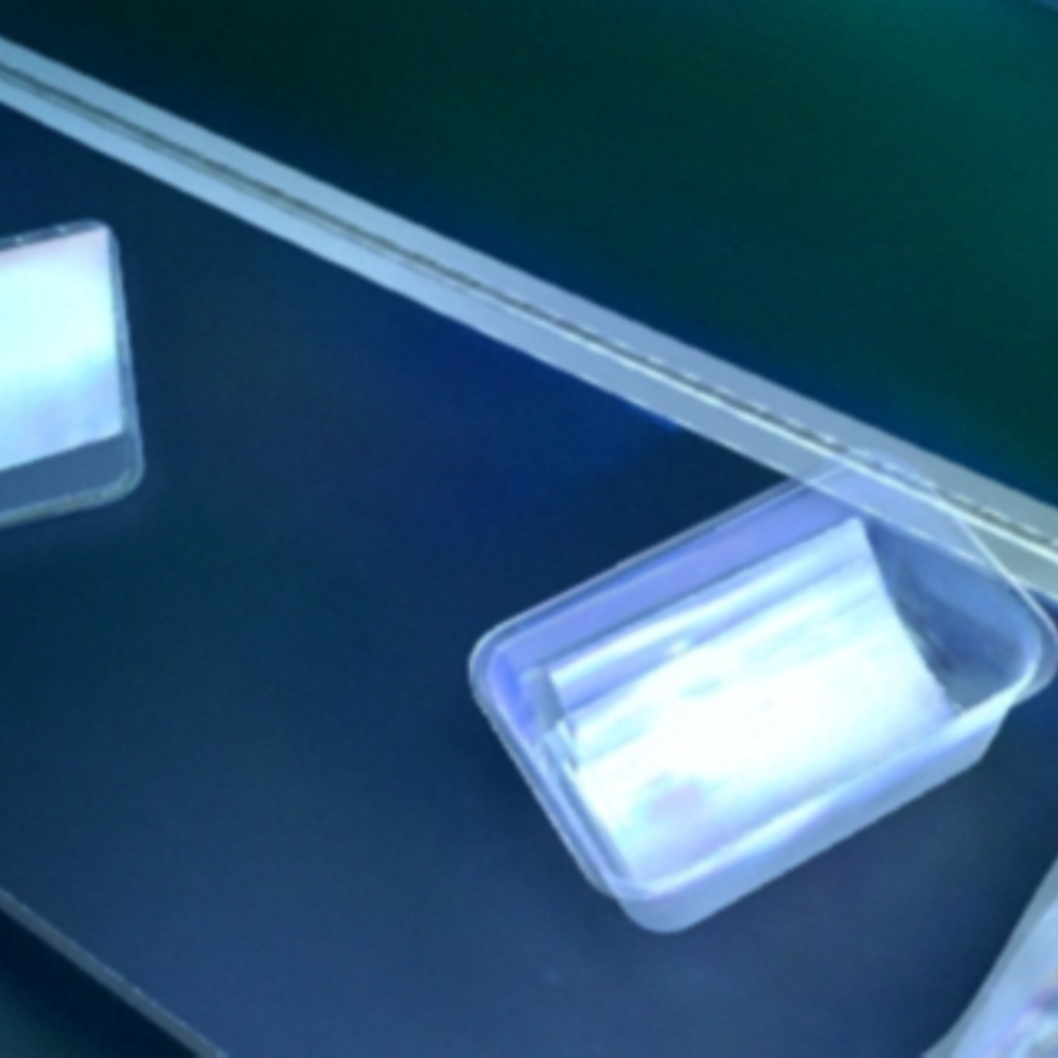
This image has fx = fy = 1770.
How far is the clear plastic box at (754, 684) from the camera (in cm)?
59.0
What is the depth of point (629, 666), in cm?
59.3
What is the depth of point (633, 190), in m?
0.82
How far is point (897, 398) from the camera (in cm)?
73.1
